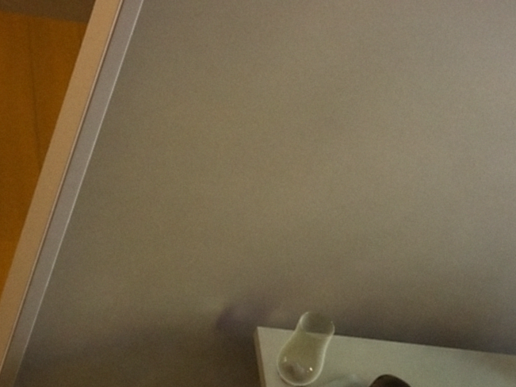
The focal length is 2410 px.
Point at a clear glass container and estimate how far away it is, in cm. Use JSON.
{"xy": [303, 342], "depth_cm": 367.1}
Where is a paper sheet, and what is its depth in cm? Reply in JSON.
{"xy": [348, 378], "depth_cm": 378.3}
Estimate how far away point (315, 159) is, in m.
3.624
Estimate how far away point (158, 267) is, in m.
3.761
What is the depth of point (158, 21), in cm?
338.4
